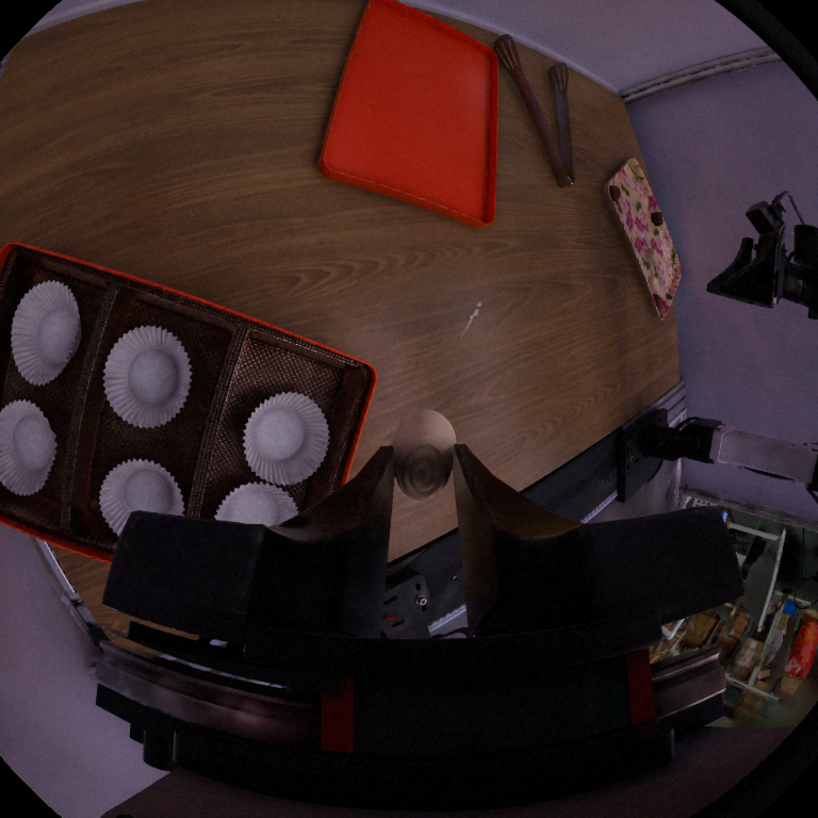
Give me the side offset to the white pleated paper cup @ [138, 360], measured from the fingertips. Roughly is fine. left: 22 centimeters
Compared with the jaws, is the white paper cup @ [29, 442] on the left or the right? left
What's the along-axis gap between the gripper tips and the white pleated paper cup @ [138, 360]? Roughly is fine. approximately 10 centimeters
